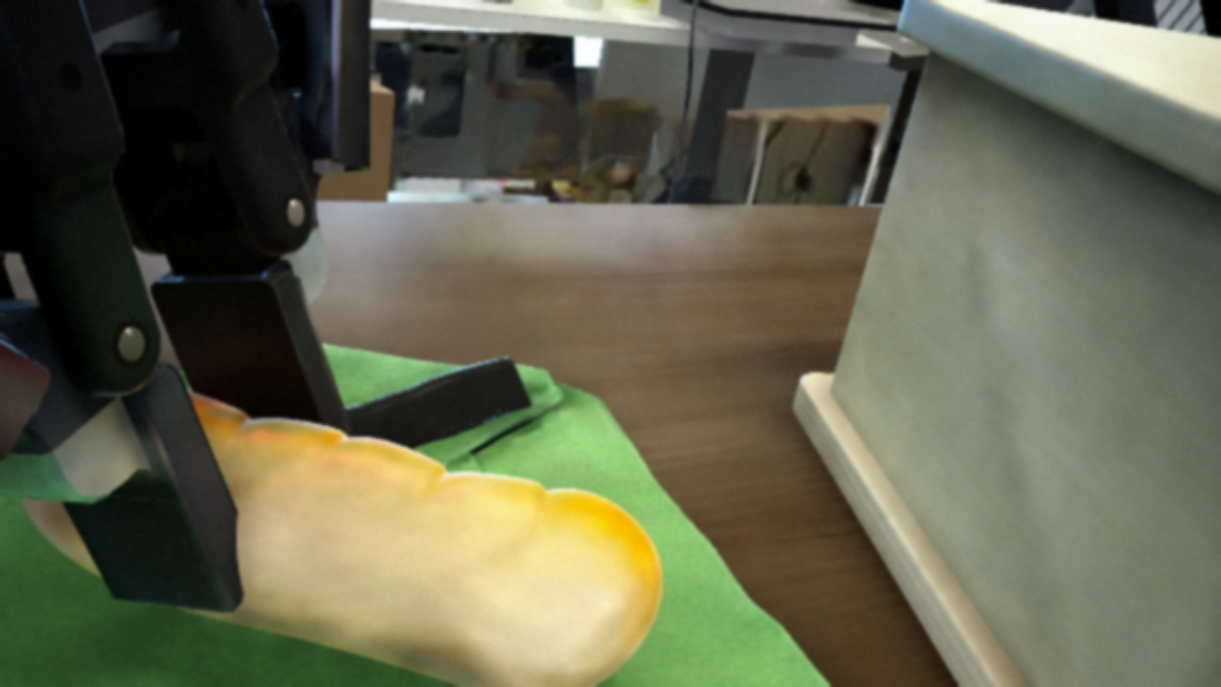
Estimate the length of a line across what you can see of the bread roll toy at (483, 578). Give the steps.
Physical size ≈ 5.9 cm
Opposite edges: (238, 516), (652, 622)
Size in the image = √((652 - 238)² + (622 - 516)²) = 427 px
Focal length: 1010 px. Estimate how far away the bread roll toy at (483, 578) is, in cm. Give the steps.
Depth = focal length · physical size / size in the image = 1010 · 5.9 / 427 = 14.0 cm
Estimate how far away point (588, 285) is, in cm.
33.3
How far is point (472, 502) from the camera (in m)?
0.141
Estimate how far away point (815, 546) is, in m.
0.223
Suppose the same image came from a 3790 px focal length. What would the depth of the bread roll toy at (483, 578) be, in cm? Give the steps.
Depth = focal length · physical size / size in the image = 3790 · 5.9 / 427 = 52.4 cm
